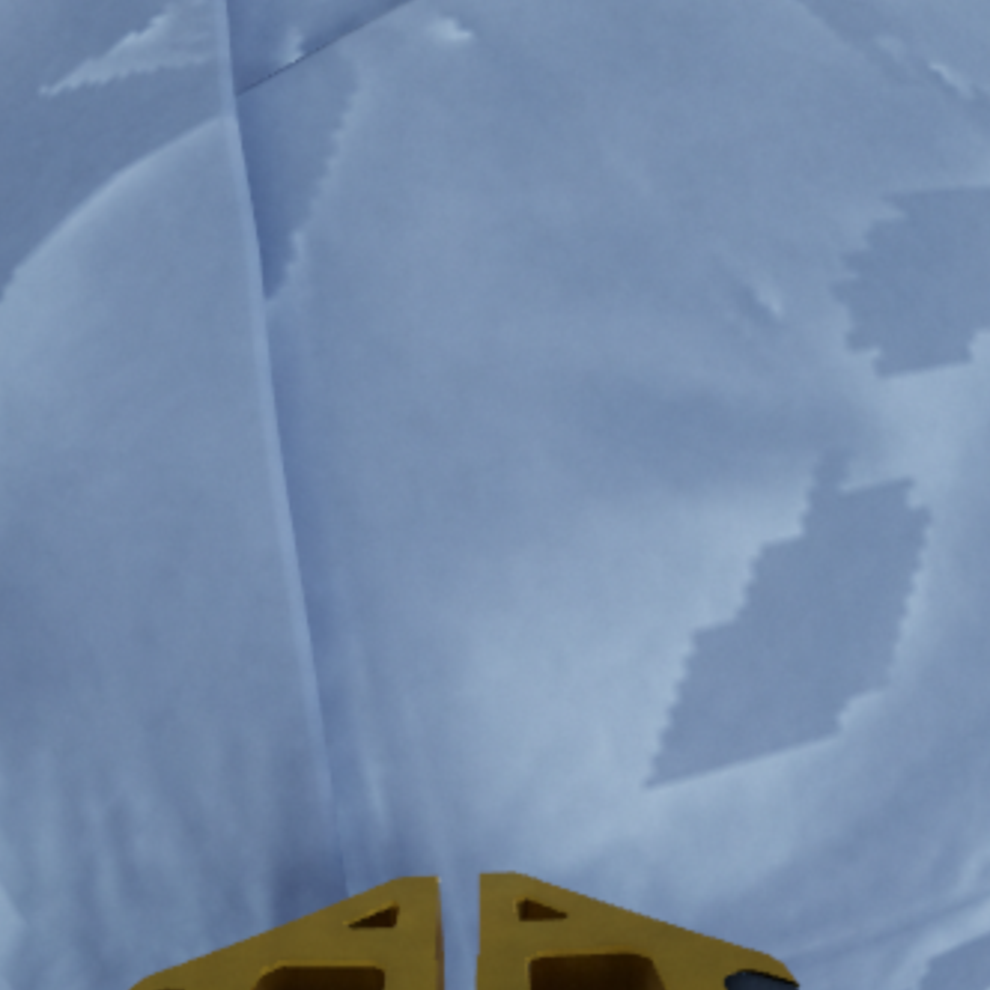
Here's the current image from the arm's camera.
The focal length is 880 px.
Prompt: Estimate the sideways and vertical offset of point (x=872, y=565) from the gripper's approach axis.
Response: 5.2 cm to the right / 3.0 cm up.

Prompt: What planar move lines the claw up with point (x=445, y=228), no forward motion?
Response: 0.1 cm to the left / 6.7 cm up.

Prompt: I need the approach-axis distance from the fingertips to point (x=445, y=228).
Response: ~4.3 cm.

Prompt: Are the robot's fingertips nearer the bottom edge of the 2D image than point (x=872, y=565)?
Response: Yes.

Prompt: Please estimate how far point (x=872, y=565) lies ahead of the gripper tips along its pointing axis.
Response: ~2.3 cm.

